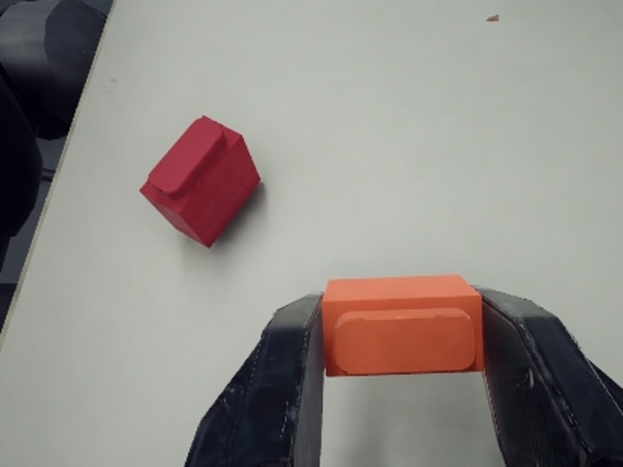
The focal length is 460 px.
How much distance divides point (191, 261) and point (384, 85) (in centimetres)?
9.9

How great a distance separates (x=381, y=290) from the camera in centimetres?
9.7

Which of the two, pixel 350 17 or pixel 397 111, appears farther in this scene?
pixel 350 17

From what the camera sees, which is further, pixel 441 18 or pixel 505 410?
pixel 441 18

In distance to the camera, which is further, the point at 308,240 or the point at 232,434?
the point at 308,240

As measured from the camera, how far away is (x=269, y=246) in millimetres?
161

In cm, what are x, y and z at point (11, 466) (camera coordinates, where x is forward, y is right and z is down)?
(14.3, -8.6, 6.7)

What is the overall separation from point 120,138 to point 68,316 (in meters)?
0.069

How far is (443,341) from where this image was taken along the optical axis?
0.278ft

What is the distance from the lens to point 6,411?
0.149 m

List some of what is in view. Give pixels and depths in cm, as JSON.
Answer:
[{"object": "dark red block", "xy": [199, 170], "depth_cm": 13.8}, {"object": "small orange block", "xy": [396, 322], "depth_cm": 8.5}]

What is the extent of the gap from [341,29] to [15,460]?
0.189 m

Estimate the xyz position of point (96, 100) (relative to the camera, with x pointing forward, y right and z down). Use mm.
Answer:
(193, -86, -54)

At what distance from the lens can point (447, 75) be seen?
18.0 cm

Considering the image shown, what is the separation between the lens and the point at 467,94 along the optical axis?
0.577 ft

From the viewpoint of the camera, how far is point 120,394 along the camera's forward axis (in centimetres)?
14.7

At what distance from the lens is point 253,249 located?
0.161 meters

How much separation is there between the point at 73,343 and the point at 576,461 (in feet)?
0.484
